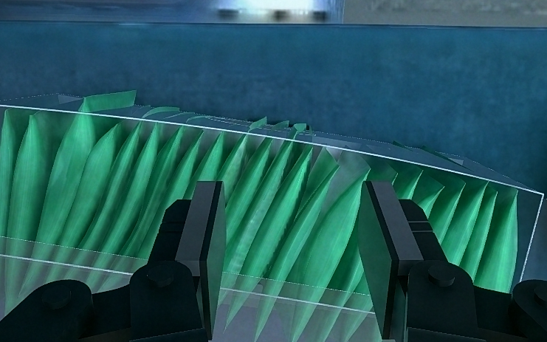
Camera-to-point at (148,79) range? Use centimeters. Leave out the unit.
31.8
What's the straight distance from the point at (214,293) over to the point at (128,294)? Use centimeters. Leave out the unit.
2.3
Compared with the point at (154,294), is the point at (204,41) farther from the camera? Return a boolean.
True
Nearer to camera: the point at (1,215), or the point at (274,114)?
point at (1,215)
In this picture, how far from the camera is the point at (128,294)? Use centimeters. Leave out the unit.
11.2
Along the viewing direction, how far away is the point at (214,293)? Use centimeters. Leave out the unit.
13.0
Give the 3D distance separating the point at (274,114) and the point at (154,294). Use centimeters. Leave out the unit.
22.7
